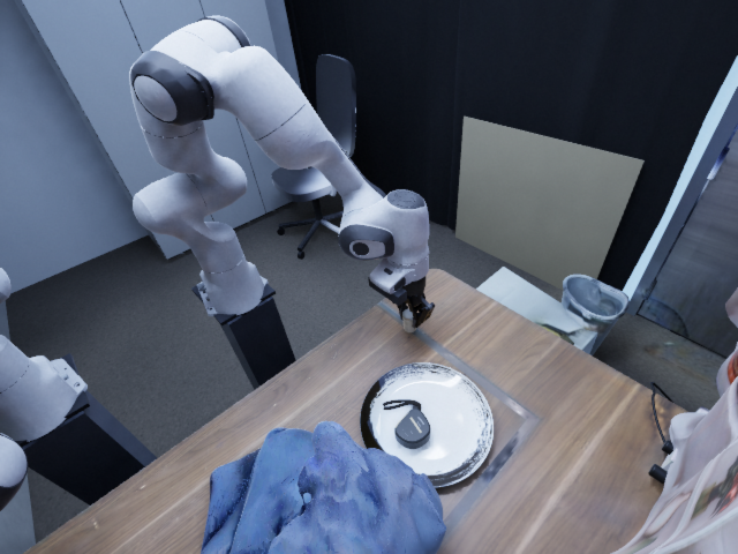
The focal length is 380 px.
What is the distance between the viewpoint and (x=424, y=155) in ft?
8.42

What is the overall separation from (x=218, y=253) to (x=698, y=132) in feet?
5.67

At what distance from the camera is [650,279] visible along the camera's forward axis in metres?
1.85

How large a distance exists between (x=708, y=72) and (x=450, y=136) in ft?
3.99

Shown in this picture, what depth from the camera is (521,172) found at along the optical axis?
6.651 feet

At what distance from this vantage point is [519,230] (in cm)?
222.4

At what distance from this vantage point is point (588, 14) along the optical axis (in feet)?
4.94

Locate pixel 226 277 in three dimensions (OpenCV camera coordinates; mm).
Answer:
(-364, 1, 981)

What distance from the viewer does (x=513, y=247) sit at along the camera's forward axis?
7.611 ft

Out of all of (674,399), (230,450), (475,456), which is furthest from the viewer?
(674,399)

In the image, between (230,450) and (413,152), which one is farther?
(413,152)

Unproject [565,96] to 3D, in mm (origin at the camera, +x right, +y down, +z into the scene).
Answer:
(879, -807, 1716)

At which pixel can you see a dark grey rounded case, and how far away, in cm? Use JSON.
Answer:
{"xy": [420, 429], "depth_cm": 72.7}

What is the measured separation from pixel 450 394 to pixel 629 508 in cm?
33.9

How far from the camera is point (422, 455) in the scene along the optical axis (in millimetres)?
721

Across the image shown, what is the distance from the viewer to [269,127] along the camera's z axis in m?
0.59

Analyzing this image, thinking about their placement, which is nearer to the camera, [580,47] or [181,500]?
[181,500]

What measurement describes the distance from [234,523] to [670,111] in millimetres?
1899
